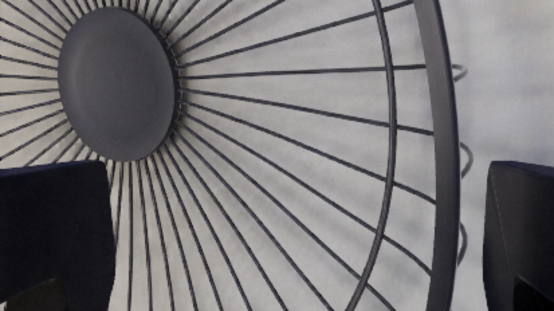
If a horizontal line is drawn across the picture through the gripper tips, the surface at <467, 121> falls above it.
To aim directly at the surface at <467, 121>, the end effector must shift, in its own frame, down.
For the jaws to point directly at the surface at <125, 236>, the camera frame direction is down.
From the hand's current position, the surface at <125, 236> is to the left.
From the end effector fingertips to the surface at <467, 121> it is 0.132 meters.
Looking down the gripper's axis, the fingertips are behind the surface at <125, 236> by 0.172 meters.
